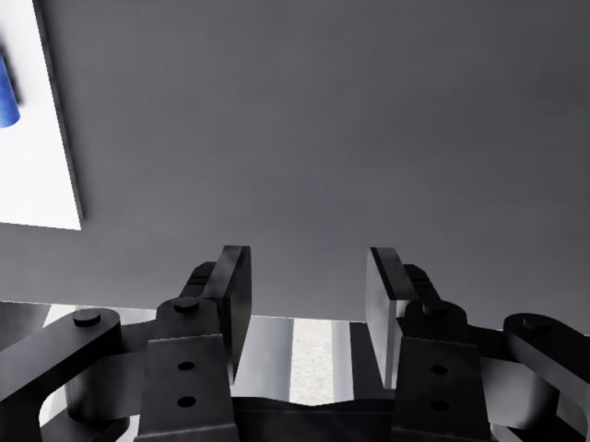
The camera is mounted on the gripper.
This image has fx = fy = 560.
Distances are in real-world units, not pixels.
Based on this photo, what's the distance between the spot at pixel (109, 184) and the spot at pixel (176, 8)? Answer in a sentence.
Answer:
Going straight from the spot at pixel (109, 184) to the spot at pixel (176, 8) covers 10.4 centimetres.
How far back from the lens is the spot at pixel (41, 73)? Answer in a sentence.
Answer:
In this image, the depth of the spot at pixel (41, 73) is roughly 23.0 centimetres.
Give me the depth of the spot at pixel (117, 238). Answer in a sentence.
Answer:
Measured from the camera, the spot at pixel (117, 238) is 31.1 centimetres away.
Estimate depth: the spot at pixel (109, 184). Answer in a sentence.
Answer:
The distance from the camera to the spot at pixel (109, 184) is 28.2 centimetres.
Which has the larger distance to the camera, the spot at pixel (439, 149) or the spot at pixel (176, 8)? Answer in a sentence.
Answer:
Depth comparison of the spot at pixel (439, 149) and the spot at pixel (176, 8): the farther is the spot at pixel (439, 149).
Need depth of the spot at pixel (533, 148) from the camera. Answer in a sentence.
Answer:
The depth at the spot at pixel (533, 148) is 26.0 centimetres.
